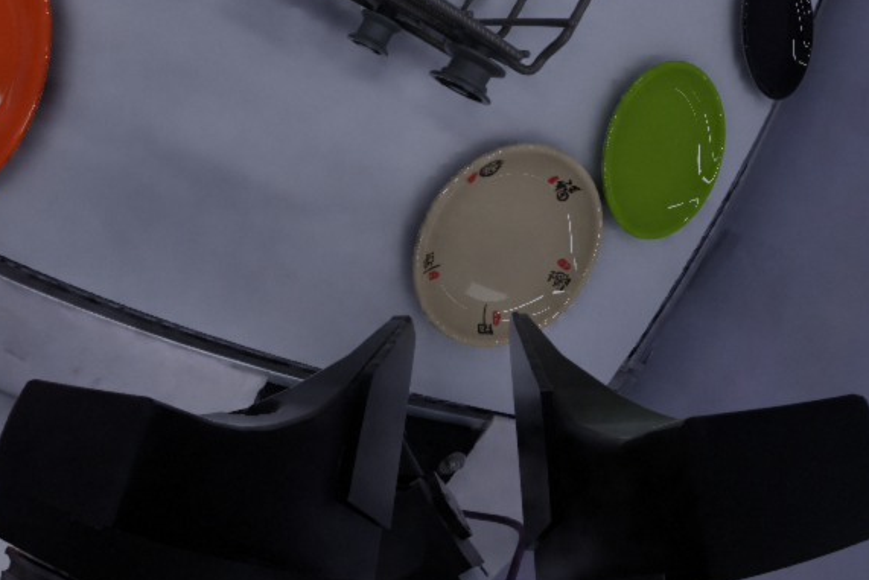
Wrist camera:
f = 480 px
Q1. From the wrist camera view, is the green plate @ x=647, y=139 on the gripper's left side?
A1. nope

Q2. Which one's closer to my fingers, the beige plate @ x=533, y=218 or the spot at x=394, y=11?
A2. spot at x=394, y=11

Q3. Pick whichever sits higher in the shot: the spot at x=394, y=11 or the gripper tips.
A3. the spot at x=394, y=11

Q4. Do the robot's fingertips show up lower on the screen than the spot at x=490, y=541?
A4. nope

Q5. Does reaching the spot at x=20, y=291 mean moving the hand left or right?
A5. left

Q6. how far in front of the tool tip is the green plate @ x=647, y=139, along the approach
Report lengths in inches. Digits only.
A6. 9.1

